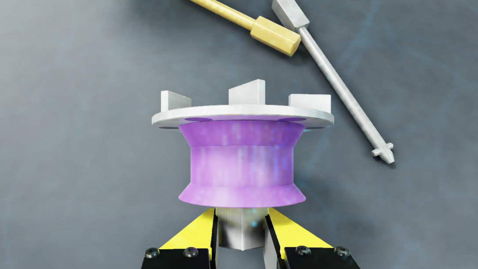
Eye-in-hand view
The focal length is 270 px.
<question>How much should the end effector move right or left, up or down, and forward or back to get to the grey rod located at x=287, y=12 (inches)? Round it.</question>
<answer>right: 1 in; up: 4 in; forward: 4 in</answer>
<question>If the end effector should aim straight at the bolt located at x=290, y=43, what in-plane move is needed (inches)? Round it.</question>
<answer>right: 1 in; up: 3 in</answer>
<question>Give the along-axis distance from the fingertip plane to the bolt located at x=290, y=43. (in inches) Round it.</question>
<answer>3 in</answer>
